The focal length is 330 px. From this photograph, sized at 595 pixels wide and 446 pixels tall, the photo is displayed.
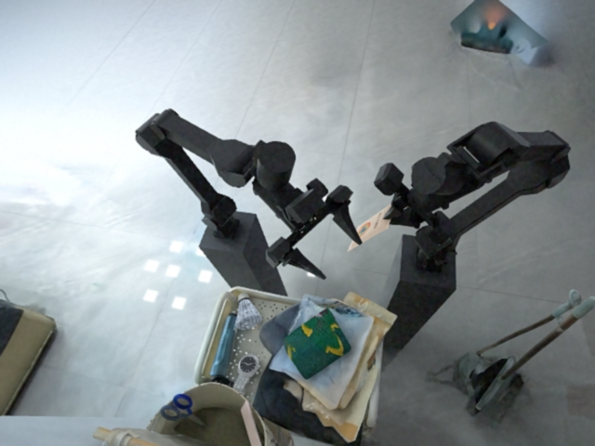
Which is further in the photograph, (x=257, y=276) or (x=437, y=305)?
(x=257, y=276)

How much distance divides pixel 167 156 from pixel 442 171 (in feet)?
1.834

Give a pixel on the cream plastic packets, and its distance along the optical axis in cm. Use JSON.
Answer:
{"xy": [340, 417], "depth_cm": 58.1}

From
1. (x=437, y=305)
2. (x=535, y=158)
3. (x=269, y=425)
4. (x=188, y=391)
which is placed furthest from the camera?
(x=437, y=305)

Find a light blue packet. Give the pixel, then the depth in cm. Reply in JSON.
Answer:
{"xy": [337, 372], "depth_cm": 58.9}

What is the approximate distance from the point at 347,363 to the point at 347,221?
257 millimetres

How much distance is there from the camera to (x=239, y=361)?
70.6cm

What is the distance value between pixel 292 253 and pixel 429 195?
264mm

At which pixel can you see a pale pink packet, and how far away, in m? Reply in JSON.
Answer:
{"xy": [369, 230], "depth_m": 0.710}

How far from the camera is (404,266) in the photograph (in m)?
0.883

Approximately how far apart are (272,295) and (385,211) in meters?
0.311

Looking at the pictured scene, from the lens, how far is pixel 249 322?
2.497 ft

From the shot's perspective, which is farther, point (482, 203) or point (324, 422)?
point (482, 203)

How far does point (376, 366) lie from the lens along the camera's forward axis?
60.4 cm

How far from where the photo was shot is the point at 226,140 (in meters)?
0.599

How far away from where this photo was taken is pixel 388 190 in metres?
0.606

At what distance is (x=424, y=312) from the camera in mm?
1037

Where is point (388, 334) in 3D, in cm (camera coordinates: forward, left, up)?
(135.4, -37.3, -45.7)

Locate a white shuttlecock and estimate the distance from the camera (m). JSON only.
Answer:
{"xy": [244, 296], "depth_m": 0.769}

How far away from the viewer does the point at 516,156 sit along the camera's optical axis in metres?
0.489

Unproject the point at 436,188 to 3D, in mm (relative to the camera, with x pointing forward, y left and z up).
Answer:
(492, -208, 52)
